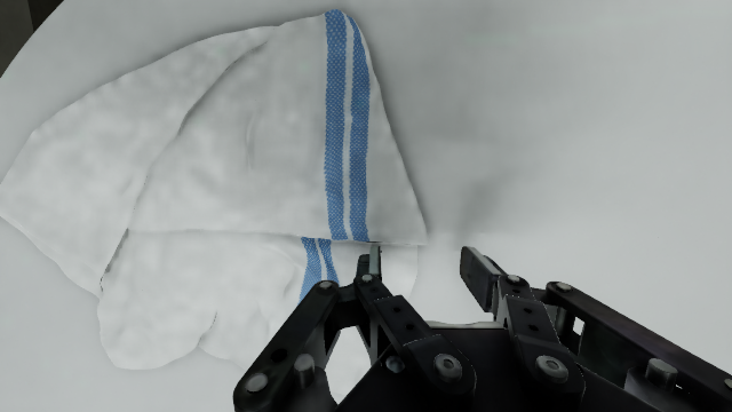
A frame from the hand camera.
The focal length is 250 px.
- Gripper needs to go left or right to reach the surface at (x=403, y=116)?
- left
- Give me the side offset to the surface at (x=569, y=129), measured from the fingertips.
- right: 9.5 cm
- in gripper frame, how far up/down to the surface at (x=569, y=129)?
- up: 8.2 cm
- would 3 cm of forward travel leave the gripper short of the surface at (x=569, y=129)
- no
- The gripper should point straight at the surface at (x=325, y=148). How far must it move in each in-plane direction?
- left: 6.0 cm; up: 7.0 cm
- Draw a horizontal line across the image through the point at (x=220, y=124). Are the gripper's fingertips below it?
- yes
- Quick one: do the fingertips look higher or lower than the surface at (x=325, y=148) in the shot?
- lower
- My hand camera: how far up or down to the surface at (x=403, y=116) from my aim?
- up: 9.0 cm
